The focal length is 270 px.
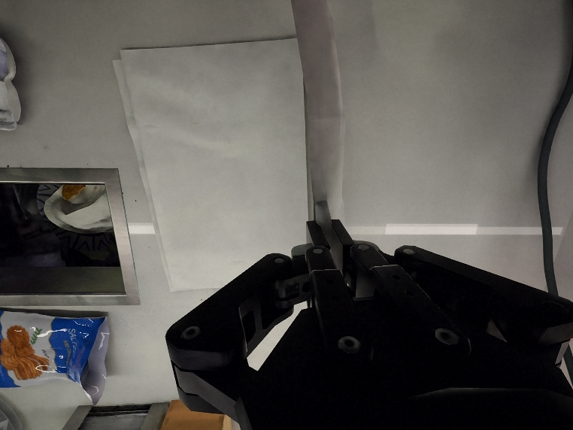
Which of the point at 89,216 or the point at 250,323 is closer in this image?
the point at 250,323

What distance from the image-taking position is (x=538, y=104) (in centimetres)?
30.8

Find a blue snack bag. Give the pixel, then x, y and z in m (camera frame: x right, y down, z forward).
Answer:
(79, 358), at (-0.273, 0.189, 0.359)

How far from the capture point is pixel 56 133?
302mm

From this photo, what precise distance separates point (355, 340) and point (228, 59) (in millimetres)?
296

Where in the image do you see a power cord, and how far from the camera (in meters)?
(548,262), 0.325 meters

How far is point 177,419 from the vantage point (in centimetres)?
40.2

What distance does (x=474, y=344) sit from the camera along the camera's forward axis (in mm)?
76

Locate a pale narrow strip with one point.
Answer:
[328,81]

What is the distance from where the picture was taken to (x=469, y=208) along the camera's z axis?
346mm

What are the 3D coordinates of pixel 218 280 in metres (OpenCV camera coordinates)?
(-0.091, 0.087, 0.364)

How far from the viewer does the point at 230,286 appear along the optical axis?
0.10m

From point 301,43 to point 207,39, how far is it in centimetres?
18.8

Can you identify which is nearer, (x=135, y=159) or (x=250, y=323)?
(x=250, y=323)

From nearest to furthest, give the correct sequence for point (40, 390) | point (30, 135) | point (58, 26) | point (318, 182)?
point (318, 182), point (58, 26), point (30, 135), point (40, 390)

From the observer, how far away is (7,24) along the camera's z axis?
0.27 m

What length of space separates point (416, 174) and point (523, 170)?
0.13 m

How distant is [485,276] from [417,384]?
59 mm

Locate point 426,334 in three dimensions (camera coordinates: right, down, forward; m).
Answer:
(0.037, 0.031, 0.072)

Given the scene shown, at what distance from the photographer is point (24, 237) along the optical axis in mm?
567
